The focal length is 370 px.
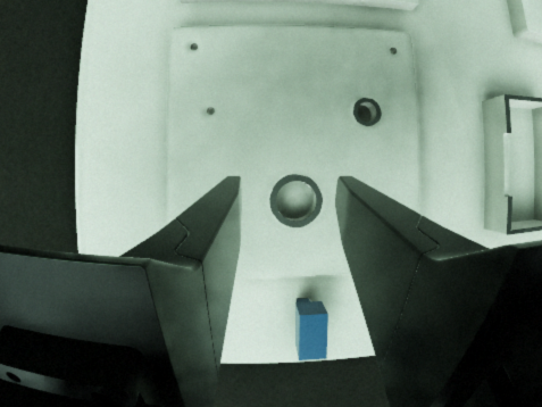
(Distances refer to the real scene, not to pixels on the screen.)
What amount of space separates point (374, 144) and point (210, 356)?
0.115 meters

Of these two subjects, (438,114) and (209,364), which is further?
(438,114)

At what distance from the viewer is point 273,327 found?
16.9 centimetres

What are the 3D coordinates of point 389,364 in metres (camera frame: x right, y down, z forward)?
(0.027, 0.038, 0.077)

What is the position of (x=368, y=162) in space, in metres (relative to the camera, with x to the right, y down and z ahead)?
(0.042, -0.017, 0.155)

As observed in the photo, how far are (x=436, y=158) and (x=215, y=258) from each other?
0.440 feet

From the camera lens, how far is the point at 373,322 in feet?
0.282

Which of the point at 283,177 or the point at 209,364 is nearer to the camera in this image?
the point at 209,364

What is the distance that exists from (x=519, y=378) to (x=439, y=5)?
18.1 cm

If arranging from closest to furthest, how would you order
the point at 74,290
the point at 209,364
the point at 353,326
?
the point at 74,290 < the point at 209,364 < the point at 353,326

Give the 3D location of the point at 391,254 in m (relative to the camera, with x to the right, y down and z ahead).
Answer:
(0.025, 0.011, 0.075)

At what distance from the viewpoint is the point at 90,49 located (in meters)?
0.154

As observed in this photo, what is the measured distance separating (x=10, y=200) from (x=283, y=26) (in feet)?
0.545

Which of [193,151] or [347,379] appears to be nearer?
[193,151]

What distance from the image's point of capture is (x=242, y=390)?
0.586 feet

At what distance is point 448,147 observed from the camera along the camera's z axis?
0.542 ft

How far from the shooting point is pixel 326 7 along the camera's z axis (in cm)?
15.6

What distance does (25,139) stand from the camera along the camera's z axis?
0.162 metres

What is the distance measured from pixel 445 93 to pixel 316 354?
0.135 metres

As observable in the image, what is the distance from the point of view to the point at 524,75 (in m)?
0.164

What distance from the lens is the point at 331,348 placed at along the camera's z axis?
17.2cm

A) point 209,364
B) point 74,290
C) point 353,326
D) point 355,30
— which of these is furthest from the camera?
point 353,326

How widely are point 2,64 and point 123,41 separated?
0.080 meters
